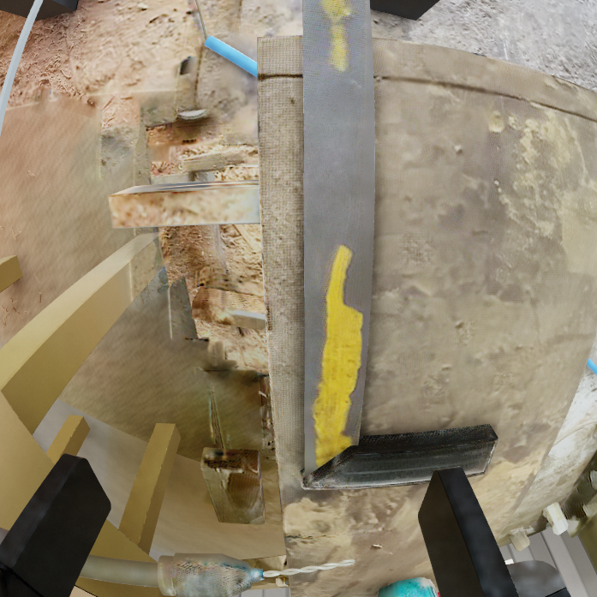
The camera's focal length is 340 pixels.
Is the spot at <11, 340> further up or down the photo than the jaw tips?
The spot at <11, 340> is further up in the photo.

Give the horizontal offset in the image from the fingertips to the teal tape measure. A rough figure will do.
It comes to 13 cm to the right.

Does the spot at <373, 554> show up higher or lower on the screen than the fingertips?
In the photo, the spot at <373, 554> appears lower than the fingertips.

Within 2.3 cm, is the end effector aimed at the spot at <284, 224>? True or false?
False

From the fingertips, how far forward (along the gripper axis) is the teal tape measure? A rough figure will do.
9 cm more.

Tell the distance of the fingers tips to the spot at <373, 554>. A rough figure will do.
The spot at <373, 554> is 31 cm away.

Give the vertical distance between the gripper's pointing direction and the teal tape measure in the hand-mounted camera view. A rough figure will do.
Roughly 36 cm down.

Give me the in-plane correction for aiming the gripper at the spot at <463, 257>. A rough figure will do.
That's 10 cm to the right and 4 cm up.

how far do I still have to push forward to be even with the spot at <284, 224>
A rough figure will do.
The spot at <284, 224>: 11 cm.

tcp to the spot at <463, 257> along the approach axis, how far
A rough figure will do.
11 cm.

